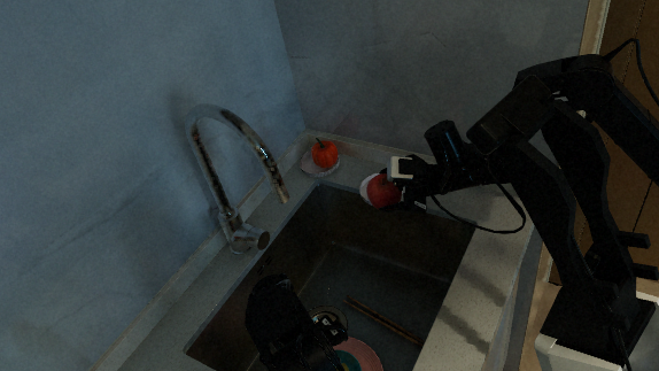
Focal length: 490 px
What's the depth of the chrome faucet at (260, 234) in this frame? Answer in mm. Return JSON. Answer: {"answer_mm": 992}
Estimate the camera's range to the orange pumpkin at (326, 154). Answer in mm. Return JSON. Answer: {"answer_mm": 1181}
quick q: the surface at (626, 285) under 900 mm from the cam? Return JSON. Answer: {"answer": true}
